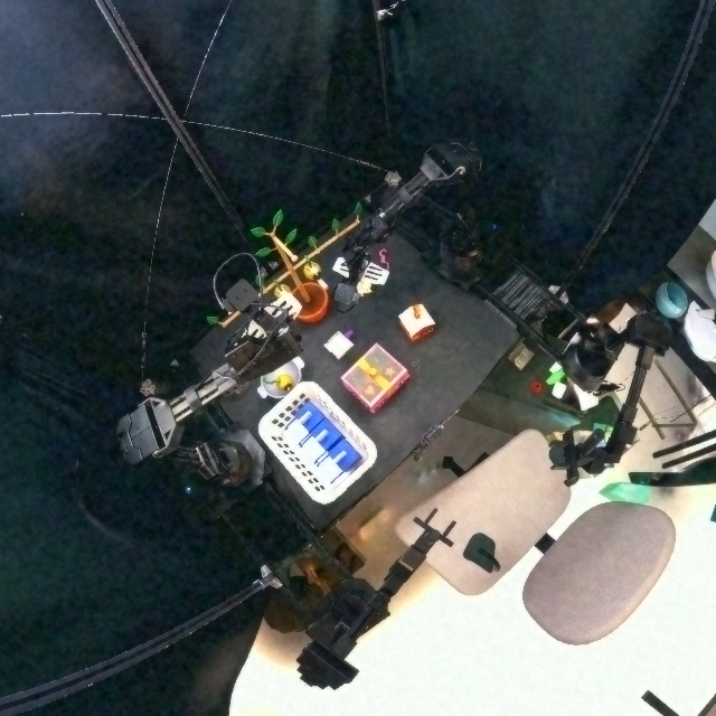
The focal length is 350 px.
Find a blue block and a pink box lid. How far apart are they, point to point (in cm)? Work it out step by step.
Blue block: pixel (340, 451), depth ≈ 84.9 cm
Pink box lid: pixel (364, 383), depth ≈ 91.4 cm
Difference in the image plane ≈ 17.7 cm
Depth difference = 91.4 − 84.9 = 6.5 cm
Straight-line distance = √(difference in the image plane² + depth difference²) = √(17.7² + 6.5²) = 18.9 cm
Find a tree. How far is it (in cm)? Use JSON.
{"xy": [313, 299], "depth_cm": 102.8}
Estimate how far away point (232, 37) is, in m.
0.482
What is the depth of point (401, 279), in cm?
107.8
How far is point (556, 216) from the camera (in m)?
0.768
